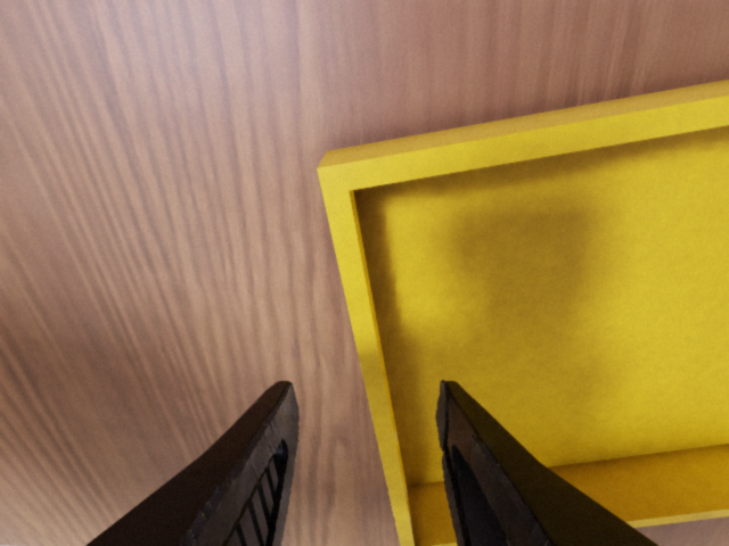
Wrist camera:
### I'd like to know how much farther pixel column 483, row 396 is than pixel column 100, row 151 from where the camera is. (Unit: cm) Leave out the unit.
5.9

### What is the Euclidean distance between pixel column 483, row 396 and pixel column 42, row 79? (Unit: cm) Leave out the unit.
23.8

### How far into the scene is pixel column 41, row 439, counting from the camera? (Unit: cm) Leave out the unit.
20.2

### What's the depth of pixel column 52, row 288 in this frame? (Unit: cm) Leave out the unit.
15.7

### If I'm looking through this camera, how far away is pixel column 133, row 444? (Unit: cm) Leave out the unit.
20.6

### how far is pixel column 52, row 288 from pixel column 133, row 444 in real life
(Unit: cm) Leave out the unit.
10.8

